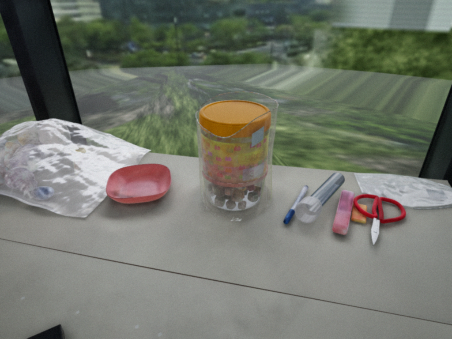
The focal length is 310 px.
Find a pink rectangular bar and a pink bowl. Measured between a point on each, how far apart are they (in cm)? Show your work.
Pink rectangular bar: pixel (344, 219), depth ~ 60.9 cm
Pink bowl: pixel (130, 187), depth ~ 73.8 cm
Offset in the image plane ~ 45.7 cm
Depth offset = 73.8 - 60.9 = 12.9 cm
Total distance = sqrt(offset in the image plane**2 + depth offset**2) = sqrt(45.7**2 + 12.9**2) = 47.5 cm
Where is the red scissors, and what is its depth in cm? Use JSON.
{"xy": [376, 233], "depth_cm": 59.0}
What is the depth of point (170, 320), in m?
0.45
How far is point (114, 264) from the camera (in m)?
0.54
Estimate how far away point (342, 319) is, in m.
0.45
